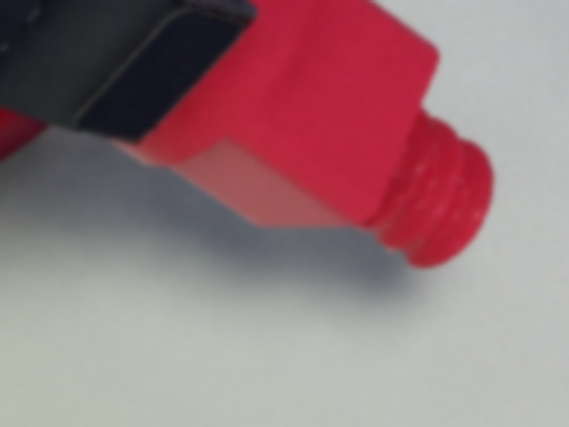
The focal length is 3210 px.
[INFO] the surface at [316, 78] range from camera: 49.1 cm
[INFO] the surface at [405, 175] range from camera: 51.0 cm
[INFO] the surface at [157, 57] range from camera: 45.6 cm
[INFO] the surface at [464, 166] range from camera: 52.0 cm
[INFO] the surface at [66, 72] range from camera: 44.7 cm
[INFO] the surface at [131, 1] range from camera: 44.3 cm
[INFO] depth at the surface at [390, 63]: 49.9 cm
